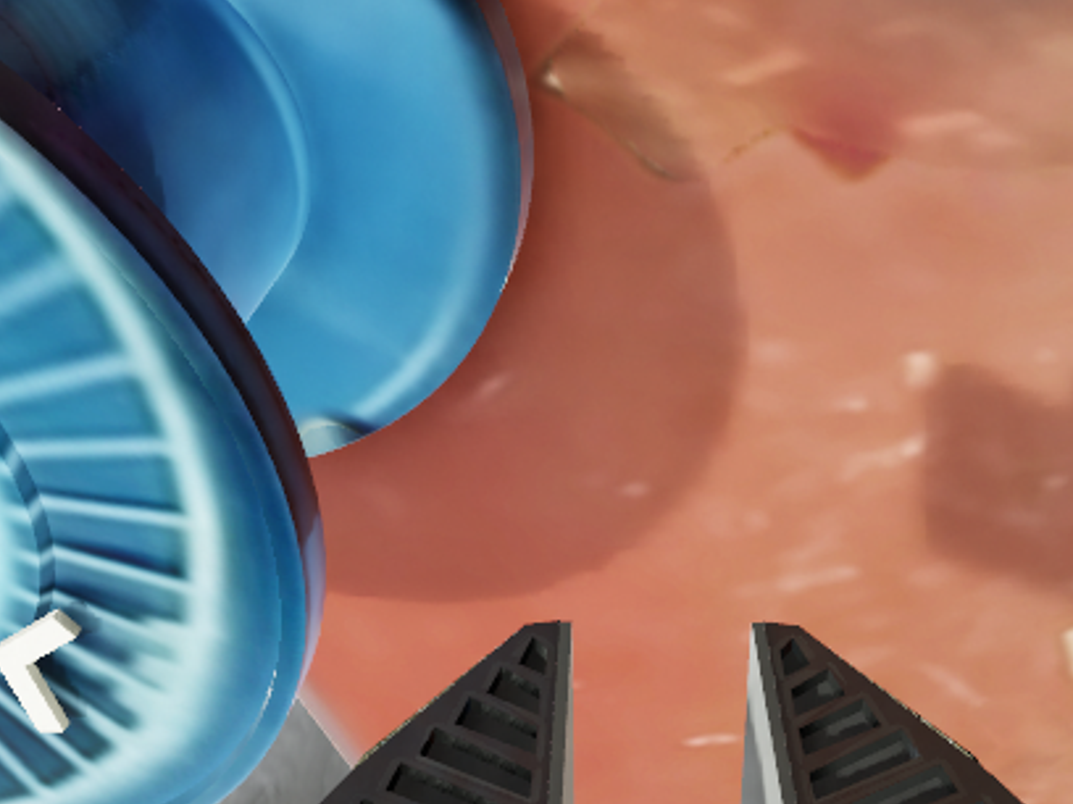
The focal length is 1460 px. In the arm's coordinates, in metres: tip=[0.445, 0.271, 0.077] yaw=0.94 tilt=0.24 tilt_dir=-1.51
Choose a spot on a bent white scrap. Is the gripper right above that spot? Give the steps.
Bent white scrap: at (35, 645)
Going straight down, the gripper lands at: (767, 207)
Gap right in the picture: about -0.071 m
Gap up in the picture: about -0.008 m
Picture right, in the arm's axes = (cos(yaw), sin(yaw)) = (cos(0.94), sin(0.94)) = (0.590, 0.808)
Picture up, in the arm's axes = (-sin(yaw), cos(yaw)) = (-0.808, 0.590)
Move = gap right * picture right + gap up * picture up = -0.071 * (0.590, 0.808) + (-0.008) * (-0.808, 0.590) = (-0.035, -0.062) m
Goal = tip + move = (0.445, 0.271) + (-0.035, -0.062) = (0.410, 0.209) m
Length of the move = sqrt((-0.035)^2 + (-0.062)^2) = 0.071 m
Lined up (within 0.02 m)? 0.071 >= 0.02, so no
